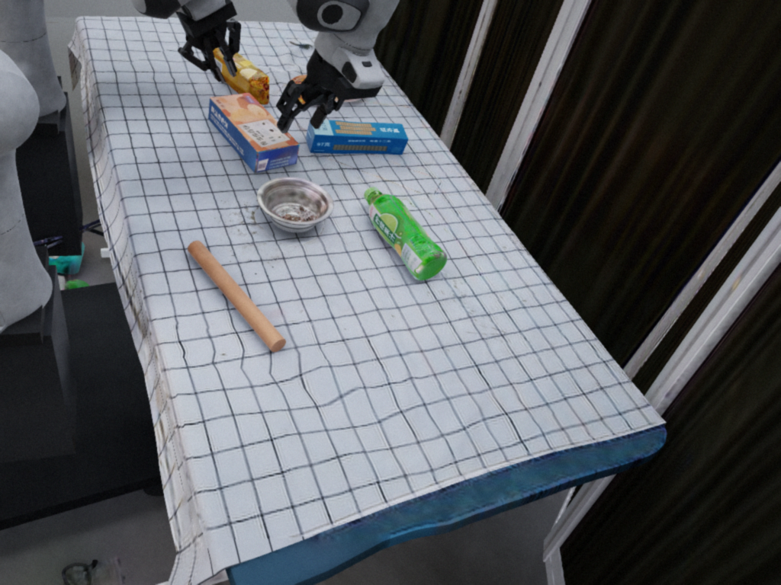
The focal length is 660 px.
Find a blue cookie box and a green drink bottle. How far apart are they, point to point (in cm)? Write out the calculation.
Blue cookie box: pixel (374, 137), depth ≈ 135.7 cm
Green drink bottle: pixel (397, 226), depth ≈ 115.5 cm
Offset in the image plane ≈ 20.9 cm
Depth offset = 135.7 − 115.5 = 20.2 cm
Total distance = √(offset in the image plane² + depth offset²) = √(20.9² + 20.2²) = 29.1 cm
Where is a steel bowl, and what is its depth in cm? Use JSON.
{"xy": [321, 201], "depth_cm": 119.0}
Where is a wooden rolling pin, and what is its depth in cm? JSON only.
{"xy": [242, 307], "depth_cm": 98.0}
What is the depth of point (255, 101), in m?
1.344
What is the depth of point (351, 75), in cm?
105.5
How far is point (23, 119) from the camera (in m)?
0.651
